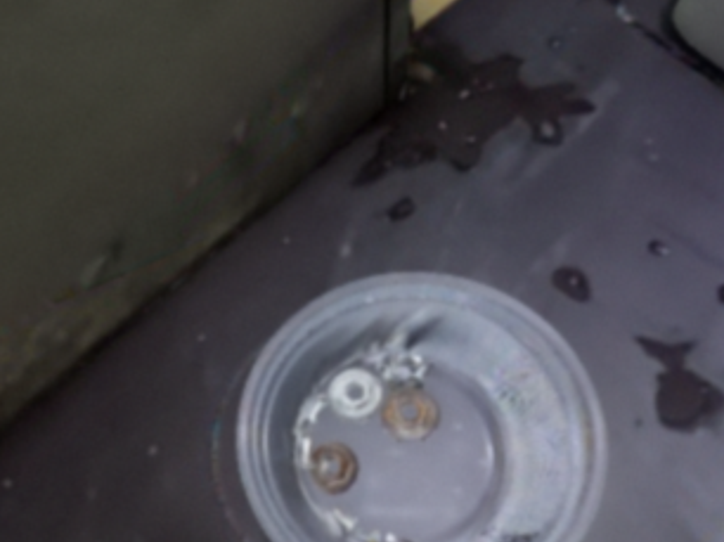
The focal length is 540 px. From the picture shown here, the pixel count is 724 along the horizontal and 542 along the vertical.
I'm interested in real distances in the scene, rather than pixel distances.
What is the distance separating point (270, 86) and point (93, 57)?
0.076 m

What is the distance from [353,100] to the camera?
0.265 metres

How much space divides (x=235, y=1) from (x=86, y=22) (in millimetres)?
51

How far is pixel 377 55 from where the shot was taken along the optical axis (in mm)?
257

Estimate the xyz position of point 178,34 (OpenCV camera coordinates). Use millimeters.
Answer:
(-59, -71, 173)

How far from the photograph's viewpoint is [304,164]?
10.48 inches

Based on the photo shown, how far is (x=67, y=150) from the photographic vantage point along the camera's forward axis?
0.163 m

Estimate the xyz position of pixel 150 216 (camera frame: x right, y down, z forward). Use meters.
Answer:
(-0.086, -0.022, 0.208)

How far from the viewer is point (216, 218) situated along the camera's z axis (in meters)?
0.241

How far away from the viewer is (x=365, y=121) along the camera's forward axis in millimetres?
283

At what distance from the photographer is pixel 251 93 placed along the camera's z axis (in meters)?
0.212

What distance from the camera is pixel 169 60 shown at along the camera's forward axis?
17.5cm

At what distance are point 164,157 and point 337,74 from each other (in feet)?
0.275

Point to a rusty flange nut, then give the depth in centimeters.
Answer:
[403,398], 21.0 centimeters
